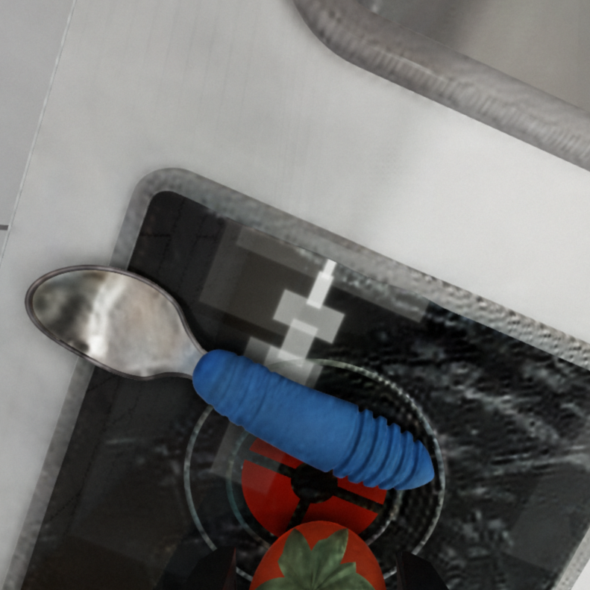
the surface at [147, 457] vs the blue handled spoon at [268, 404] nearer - the blue handled spoon at [268, 404]
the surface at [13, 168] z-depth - 4.6 inches
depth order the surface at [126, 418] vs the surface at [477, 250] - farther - the surface at [126, 418]
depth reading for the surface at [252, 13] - 4.0 inches
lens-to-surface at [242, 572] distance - 5.0 inches
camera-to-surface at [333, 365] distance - 4.3 inches
